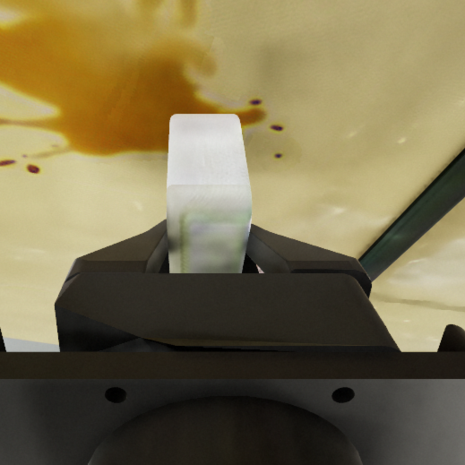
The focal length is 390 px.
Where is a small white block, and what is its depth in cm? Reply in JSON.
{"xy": [202, 178], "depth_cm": 13.1}
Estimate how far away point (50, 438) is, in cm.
7.3
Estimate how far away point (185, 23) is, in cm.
16.7
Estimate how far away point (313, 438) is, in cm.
6.5
